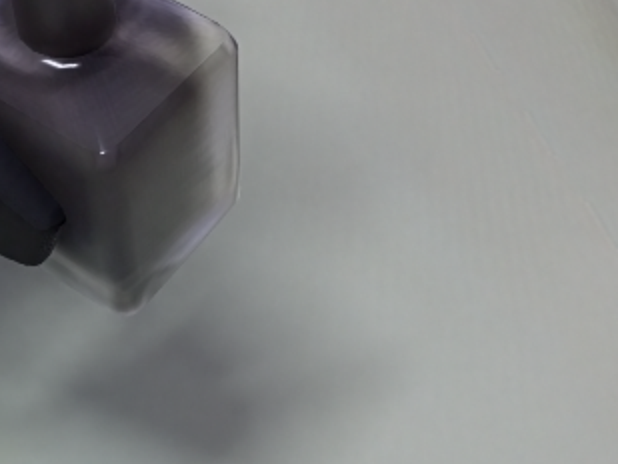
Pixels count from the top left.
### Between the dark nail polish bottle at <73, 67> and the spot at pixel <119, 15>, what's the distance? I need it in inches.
0.4

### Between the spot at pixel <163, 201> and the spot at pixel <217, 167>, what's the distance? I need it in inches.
0.5

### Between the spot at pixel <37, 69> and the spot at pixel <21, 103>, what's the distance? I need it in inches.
0.2

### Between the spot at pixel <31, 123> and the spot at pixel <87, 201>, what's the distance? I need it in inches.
0.4

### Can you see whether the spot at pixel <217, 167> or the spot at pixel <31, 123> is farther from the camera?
spot at pixel <217, 167>

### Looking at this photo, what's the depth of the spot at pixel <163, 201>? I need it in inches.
5.2

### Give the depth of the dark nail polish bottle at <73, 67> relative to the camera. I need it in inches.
4.9

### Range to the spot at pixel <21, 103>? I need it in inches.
4.8

